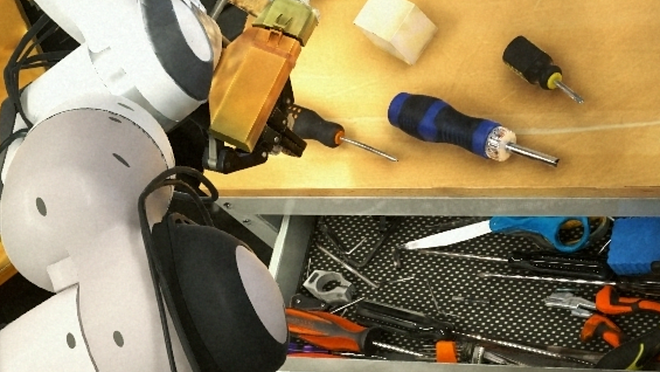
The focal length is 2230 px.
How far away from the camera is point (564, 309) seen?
203.1 centimetres

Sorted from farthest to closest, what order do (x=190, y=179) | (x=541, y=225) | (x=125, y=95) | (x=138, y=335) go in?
(x=190, y=179) > (x=541, y=225) > (x=125, y=95) > (x=138, y=335)

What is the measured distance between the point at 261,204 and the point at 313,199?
0.07m

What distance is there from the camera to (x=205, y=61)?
175.4 centimetres

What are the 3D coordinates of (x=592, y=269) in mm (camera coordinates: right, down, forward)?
(237, 75, 2010)

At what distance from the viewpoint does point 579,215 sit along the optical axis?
1.99 m

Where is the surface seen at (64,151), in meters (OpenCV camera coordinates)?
(-0.171, -0.022, 1.444)

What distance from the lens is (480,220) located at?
2.11 meters

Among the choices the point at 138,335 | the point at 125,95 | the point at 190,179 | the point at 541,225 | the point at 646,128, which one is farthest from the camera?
the point at 190,179

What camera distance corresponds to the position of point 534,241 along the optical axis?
206.7cm

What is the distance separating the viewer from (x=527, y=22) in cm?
204.5

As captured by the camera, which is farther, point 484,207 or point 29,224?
point 484,207

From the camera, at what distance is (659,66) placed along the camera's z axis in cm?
195.0

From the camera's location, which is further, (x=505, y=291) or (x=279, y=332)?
(x=505, y=291)

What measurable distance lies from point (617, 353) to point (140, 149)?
2.005 ft

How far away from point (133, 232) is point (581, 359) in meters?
0.67

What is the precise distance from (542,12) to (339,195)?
255 mm

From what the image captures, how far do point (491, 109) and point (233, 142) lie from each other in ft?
0.95

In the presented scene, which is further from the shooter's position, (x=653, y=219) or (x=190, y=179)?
(x=190, y=179)

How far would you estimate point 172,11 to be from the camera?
5.726 feet

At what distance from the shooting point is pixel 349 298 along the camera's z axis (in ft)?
7.06

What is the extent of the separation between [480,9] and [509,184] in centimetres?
19.5

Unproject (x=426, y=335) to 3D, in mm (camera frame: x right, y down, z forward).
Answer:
(90, 138, 2073)
